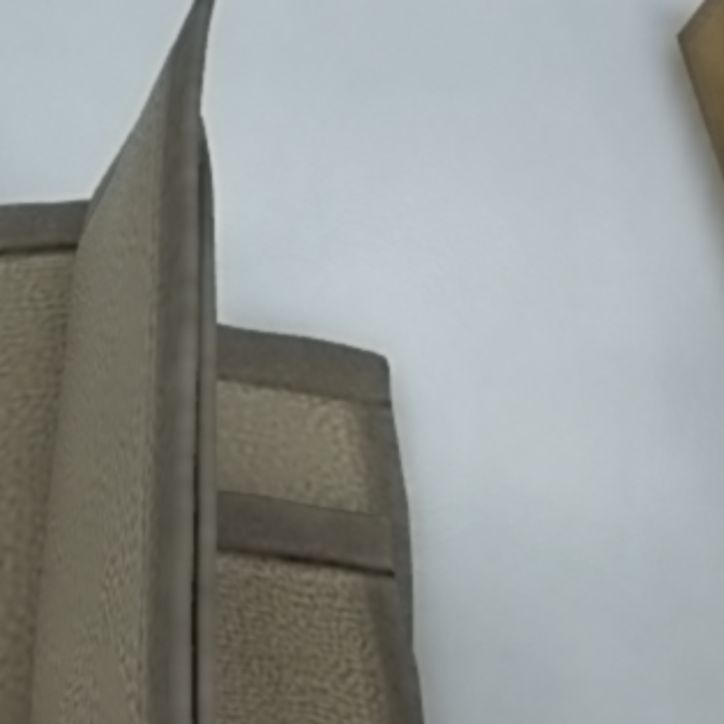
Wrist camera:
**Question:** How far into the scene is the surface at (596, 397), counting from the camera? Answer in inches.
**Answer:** ~15.1 inches

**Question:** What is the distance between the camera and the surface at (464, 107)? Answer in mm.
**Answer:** ~433 millimeters

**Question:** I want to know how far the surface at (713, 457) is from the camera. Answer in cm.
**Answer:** ~38.9 centimeters

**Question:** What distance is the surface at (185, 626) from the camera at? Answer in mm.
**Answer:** ~161 millimeters

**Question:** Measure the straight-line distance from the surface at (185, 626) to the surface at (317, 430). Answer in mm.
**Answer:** ~169 millimeters

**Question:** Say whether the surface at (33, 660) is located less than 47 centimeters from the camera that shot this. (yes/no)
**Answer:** yes

